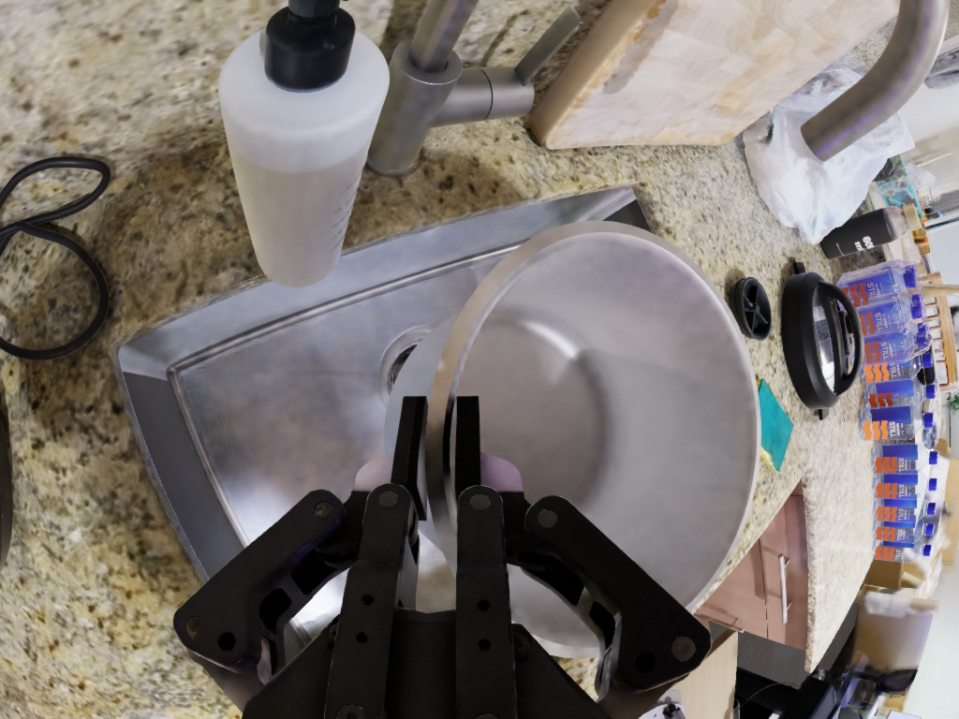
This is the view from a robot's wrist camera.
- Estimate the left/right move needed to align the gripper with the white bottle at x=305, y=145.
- Close to 43 mm left.
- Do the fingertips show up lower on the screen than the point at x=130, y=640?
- No.
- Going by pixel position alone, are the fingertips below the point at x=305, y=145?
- Yes.
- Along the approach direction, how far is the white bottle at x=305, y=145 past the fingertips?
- Still 28 mm.
